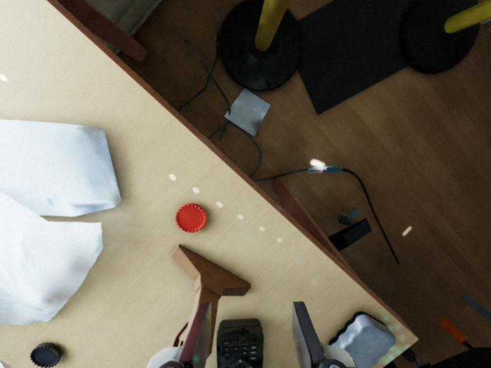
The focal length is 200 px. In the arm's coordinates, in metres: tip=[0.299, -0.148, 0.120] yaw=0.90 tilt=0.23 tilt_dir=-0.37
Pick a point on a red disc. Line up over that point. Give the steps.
Red disc: at (187, 215)
Where the gripper would land: (244, 224)
Gap right in the image ≈ -0.061 m
Gap up in the image ≈ 0.016 m
Image right, in the arm's axes = (cos(yaw), sin(yaw)) = (cos(0.90), sin(0.90)) = (0.622, 0.783)
Image up, in the arm's axes = (-sin(yaw), cos(yaw)) = (-0.783, 0.622)
Move = gap right · image right + gap up · image up = -0.061 · (0.622, 0.783) + 0.016 · (-0.783, 0.622) = (-0.050, -0.038) m
Target = tip + move = (0.299, -0.148) + (-0.050, -0.038) = (0.249, -0.186) m
Distance to move = √((-0.050)² + (-0.038)²) = 0.063 m
Lined up before moving (within 0.02 m)? 0.063 ≥ 0.02, so no
